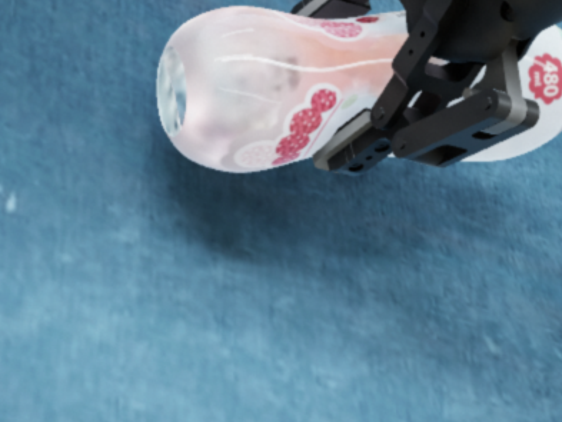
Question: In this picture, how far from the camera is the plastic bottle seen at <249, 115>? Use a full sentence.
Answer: The range from the camera to the plastic bottle seen at <249, 115> is 111.8 cm.

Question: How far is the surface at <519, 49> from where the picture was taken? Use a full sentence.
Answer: The photo places the surface at <519, 49> at a depth of 109.5 cm.

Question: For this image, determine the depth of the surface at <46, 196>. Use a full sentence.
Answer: The depth of the surface at <46, 196> is 114.5 cm.

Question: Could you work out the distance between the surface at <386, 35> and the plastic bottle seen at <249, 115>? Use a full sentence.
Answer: The 3D distance between the surface at <386, 35> and the plastic bottle seen at <249, 115> comes to 7.4 cm.

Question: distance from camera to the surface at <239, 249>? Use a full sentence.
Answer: The surface at <239, 249> appears at a camera distance of 118.5 cm.

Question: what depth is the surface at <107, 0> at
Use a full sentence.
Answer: In this image, the depth of the surface at <107, 0> is roughly 122.1 cm.

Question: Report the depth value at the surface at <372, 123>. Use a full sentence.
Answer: The photo places the surface at <372, 123> at a depth of 112.6 cm.

